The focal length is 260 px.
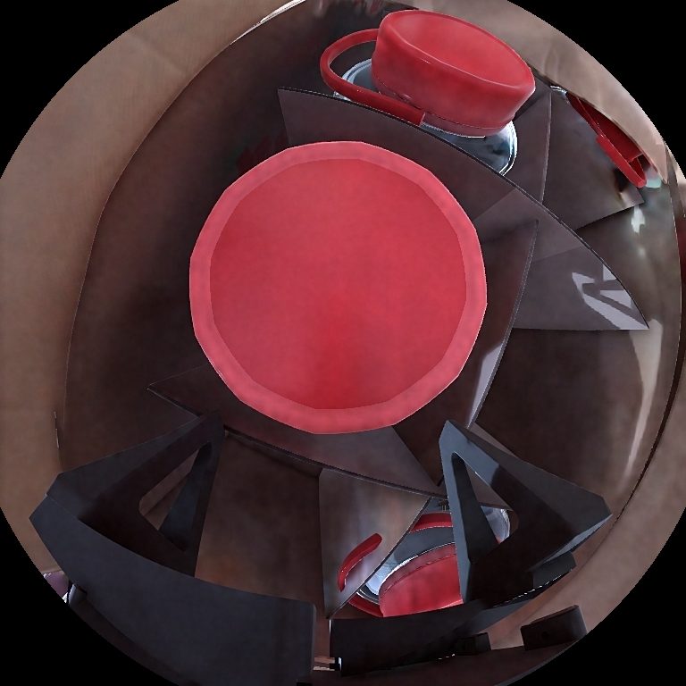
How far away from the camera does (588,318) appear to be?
180mm

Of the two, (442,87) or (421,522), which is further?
(421,522)

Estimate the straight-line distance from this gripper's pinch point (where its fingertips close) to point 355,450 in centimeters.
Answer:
3.8

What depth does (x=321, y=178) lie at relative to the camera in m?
0.077

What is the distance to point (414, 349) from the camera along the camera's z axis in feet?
0.270

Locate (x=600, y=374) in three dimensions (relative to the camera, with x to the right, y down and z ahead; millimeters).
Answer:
(258, 32, 170)

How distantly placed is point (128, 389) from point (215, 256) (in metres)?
0.111

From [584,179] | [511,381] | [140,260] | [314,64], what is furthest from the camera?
[511,381]

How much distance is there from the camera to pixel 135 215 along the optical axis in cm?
8.4

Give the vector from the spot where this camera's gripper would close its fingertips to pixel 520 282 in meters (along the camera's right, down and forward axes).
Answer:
(0.100, -0.070, 0.008)

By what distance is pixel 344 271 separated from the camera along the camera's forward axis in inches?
3.14

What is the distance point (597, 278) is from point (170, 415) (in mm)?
349

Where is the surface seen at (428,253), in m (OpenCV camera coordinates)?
(0.028, -0.030, 0.080)

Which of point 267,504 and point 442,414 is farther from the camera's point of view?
point 267,504

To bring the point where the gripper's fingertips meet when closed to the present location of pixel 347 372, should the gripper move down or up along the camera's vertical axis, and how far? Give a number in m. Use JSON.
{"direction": "up", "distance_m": 0.028}

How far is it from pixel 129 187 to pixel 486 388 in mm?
195

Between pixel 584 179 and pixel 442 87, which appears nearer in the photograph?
pixel 442 87

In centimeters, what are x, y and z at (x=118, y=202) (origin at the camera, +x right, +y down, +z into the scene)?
(-9.5, -5.9, 7.0)

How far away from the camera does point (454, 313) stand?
0.268 ft

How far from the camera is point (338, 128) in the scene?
114 mm

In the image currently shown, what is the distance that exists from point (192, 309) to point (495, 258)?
0.570 ft

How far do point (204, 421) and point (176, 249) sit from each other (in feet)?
0.333

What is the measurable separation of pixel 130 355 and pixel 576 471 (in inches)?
14.12

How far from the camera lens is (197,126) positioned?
0.284 ft

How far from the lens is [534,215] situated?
0.109 m

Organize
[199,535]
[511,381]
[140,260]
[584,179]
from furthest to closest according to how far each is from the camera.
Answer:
[511,381] → [584,179] → [140,260] → [199,535]

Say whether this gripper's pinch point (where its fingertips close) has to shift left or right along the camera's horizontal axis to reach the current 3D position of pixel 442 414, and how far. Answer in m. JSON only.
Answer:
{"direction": "right", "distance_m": 0.066}
